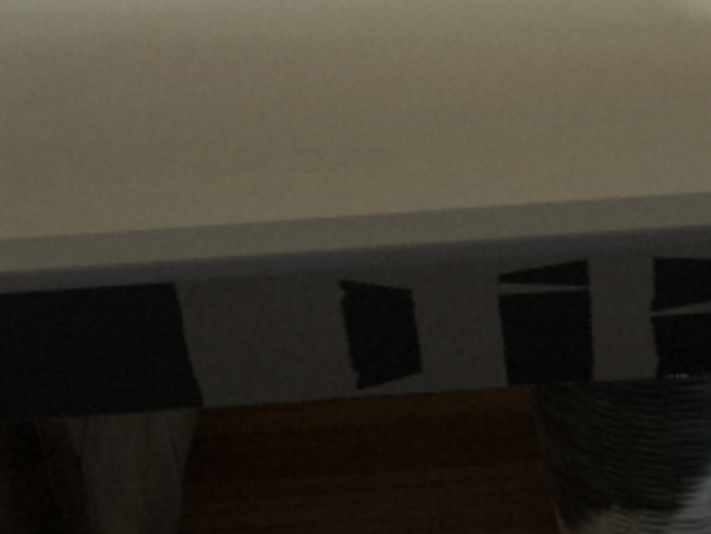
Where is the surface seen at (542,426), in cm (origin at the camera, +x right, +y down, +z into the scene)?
(14.3, 12.2, 153.1)

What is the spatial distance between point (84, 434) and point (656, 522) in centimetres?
43.2

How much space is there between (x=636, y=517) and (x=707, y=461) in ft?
0.291

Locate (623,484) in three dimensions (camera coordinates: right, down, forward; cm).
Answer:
(19.9, 16.2, 148.4)

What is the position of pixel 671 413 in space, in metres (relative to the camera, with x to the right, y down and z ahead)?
(0.223, 0.103, 1.410)

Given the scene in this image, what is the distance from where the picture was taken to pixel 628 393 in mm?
1406

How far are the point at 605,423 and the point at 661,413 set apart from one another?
1.90 inches

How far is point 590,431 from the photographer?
1461mm

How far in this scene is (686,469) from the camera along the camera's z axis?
4.764ft

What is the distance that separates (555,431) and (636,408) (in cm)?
10.6

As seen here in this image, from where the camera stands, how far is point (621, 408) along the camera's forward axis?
1.421 metres

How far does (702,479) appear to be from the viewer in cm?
146.0

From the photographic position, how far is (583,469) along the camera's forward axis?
150.4cm

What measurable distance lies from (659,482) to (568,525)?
0.145 m

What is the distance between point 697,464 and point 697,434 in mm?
35

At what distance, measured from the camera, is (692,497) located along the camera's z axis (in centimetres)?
147.5

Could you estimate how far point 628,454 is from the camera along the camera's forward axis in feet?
4.774

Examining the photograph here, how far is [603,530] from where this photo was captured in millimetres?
1542
